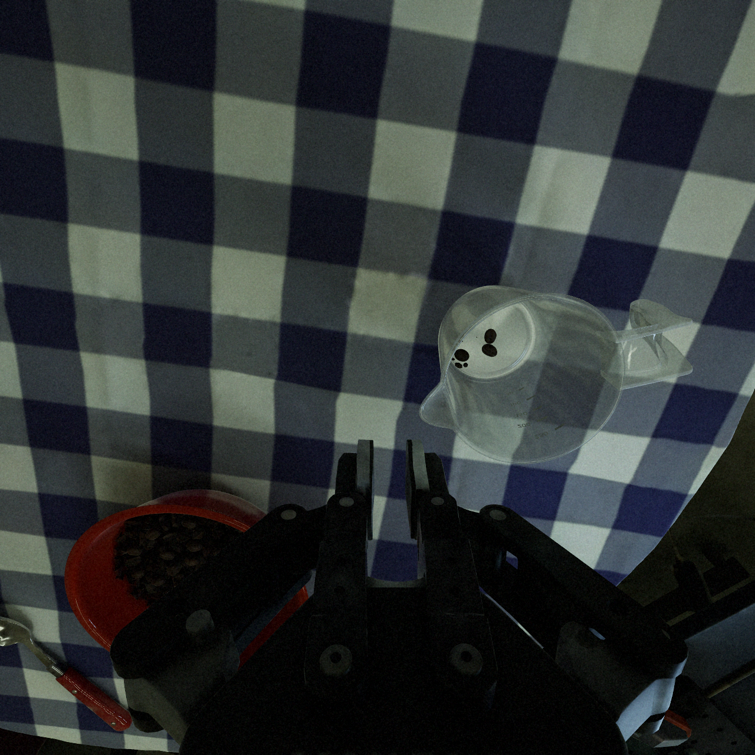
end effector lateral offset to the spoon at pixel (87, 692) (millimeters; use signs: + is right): -271
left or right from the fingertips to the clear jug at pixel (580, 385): right
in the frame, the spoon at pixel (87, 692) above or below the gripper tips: below
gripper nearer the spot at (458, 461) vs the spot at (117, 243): spot at (458, 461)
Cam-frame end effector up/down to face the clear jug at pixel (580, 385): up
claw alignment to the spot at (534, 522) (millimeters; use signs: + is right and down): [+114, +126]
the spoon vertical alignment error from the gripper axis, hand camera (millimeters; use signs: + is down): +316
